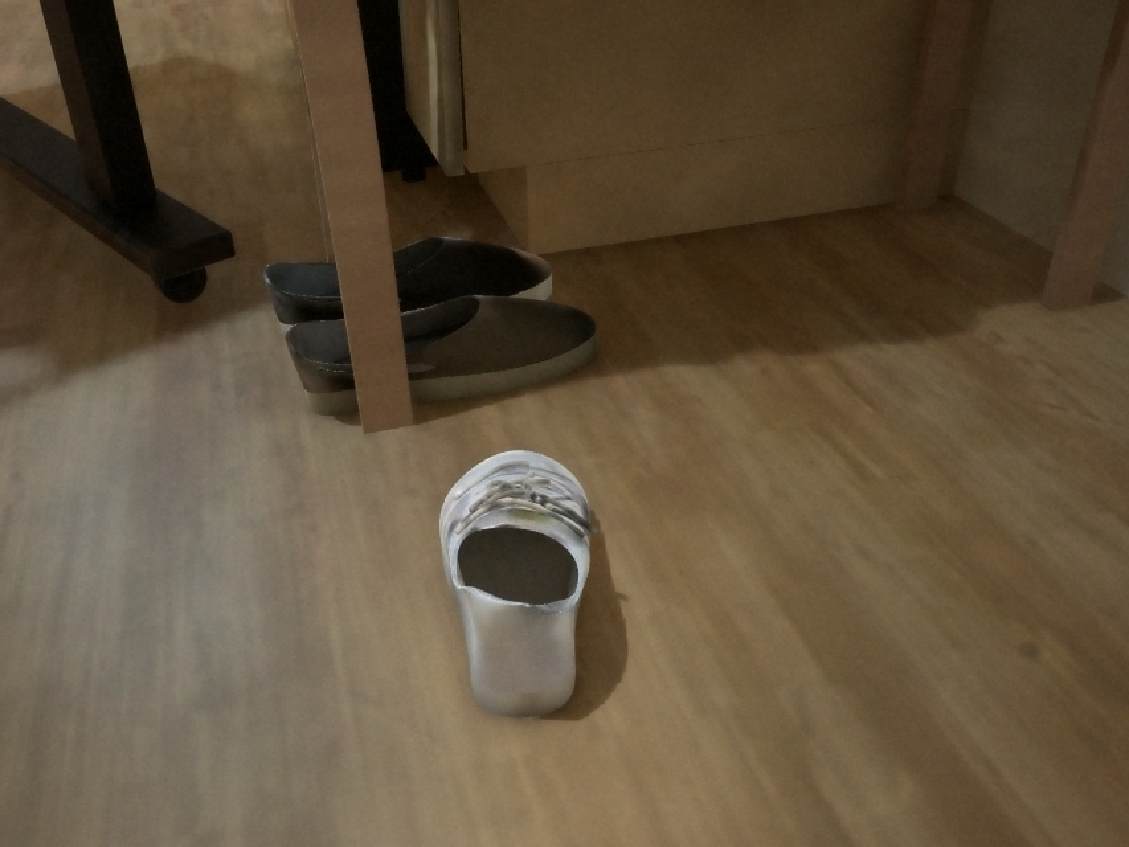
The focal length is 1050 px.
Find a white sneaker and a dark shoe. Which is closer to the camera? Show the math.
White sneaker: pixel (493, 555), depth ≈ 68.9 cm
Dark shoe: pixel (493, 332), depth ≈ 87.4 cm
Depths: 68.9 < 87.4
Closer to the camera: white sneaker
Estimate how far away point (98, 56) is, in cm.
99.1
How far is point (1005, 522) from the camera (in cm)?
73.1
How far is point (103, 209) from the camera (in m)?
1.06
